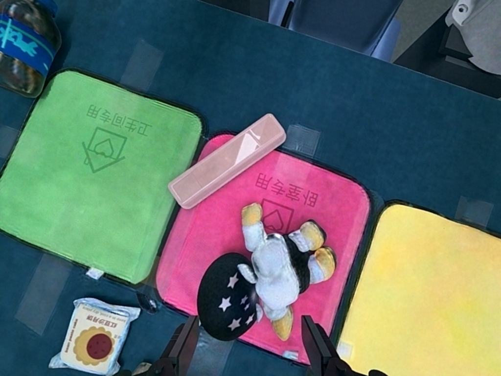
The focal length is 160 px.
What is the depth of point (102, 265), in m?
0.252
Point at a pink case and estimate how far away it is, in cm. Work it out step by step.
Position in the image: (216, 171)
Edges: (174, 198), (279, 123)
Apparent size = sqrt((279 - 174)^2 + (198 - 123)^2) = 129 px
Actual size ≈ 18.9 cm
Distance = focal length * actual size / apparent size = 160 * 18.9 / 129 = 23.4 cm
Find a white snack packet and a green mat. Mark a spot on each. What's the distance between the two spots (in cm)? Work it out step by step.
White snack packet: pixel (97, 336), depth ≈ 23.0 cm
Green mat: pixel (113, 224), depth ≈ 25.6 cm
Gap across the image ≈ 15.6 cm
Depth gap = 25.6 - 23.0 = 2.6 cm
Total distance = sqrt(gap across the image^2 + depth gap^2) = sqrt(15.6^2 + 2.6^2) = 15.8 cm
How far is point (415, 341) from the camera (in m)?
0.239
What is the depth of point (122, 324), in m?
0.236
